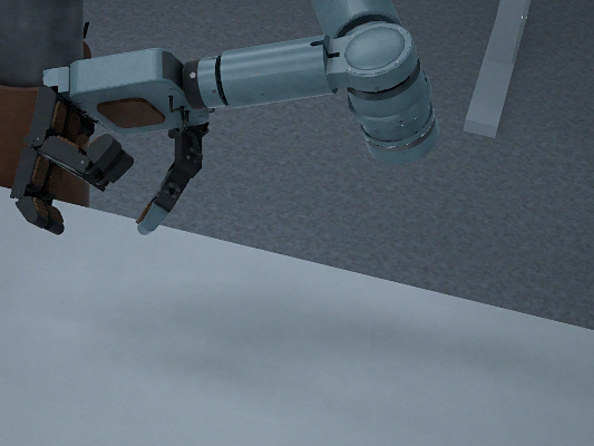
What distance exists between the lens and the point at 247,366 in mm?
1310

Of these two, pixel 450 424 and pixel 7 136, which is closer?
pixel 450 424

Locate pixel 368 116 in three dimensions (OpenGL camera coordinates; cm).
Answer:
(5.8, 8.6, -108.0)

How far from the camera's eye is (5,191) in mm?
1487

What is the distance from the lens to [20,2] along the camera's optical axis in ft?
4.798

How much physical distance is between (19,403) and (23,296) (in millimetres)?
150

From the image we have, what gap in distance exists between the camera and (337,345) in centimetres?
134.8

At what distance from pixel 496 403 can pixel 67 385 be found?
417 mm

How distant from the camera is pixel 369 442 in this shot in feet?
4.098

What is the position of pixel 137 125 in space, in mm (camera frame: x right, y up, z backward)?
(-137, 84, -1143)

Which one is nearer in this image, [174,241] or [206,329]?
[206,329]

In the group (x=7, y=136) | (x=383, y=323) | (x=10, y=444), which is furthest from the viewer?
(x=7, y=136)

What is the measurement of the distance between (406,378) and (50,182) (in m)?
0.407

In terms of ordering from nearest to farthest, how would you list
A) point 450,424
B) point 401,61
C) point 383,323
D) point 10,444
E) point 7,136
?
point 401,61 → point 10,444 → point 450,424 → point 383,323 → point 7,136

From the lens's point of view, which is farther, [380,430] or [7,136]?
[7,136]

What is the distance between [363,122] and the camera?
1084 millimetres

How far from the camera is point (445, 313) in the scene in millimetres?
1403

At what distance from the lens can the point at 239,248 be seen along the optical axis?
4.764 ft

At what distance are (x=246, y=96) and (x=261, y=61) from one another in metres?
0.031

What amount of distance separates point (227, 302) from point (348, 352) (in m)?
0.138

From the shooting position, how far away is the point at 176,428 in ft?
4.055

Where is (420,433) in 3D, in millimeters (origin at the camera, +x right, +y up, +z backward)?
(117, -199, -1265)

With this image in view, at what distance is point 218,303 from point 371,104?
0.386 metres
